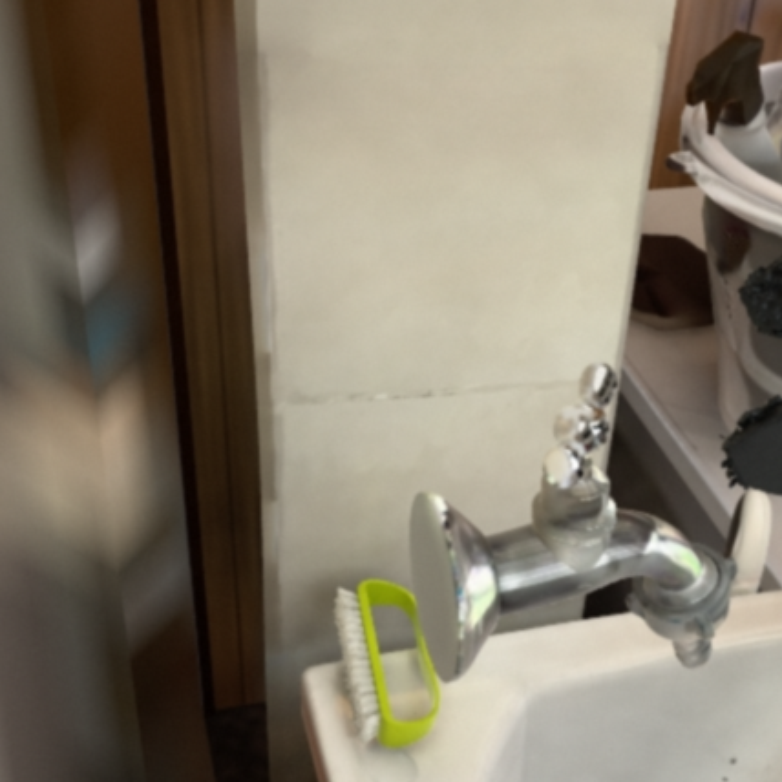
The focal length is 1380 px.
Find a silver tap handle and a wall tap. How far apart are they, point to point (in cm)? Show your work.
Silver tap handle: at (561, 468), depth: about 36.3 cm
Wall tap: at (547, 561), depth: about 39.9 cm
Difference across the image: about 2.6 cm
Depth difference = 39.9 - 36.3 = 3.6 cm
Straight-line distance = sqrt(difference across the image^2 + depth difference^2) = sqrt(2.6^2 + 3.6^2) = 4.4 cm
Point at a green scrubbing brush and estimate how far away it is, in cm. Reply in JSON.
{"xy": [373, 720], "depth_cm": 71.7}
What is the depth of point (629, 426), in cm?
114.9
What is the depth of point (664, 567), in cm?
41.6
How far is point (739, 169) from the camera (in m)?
0.90
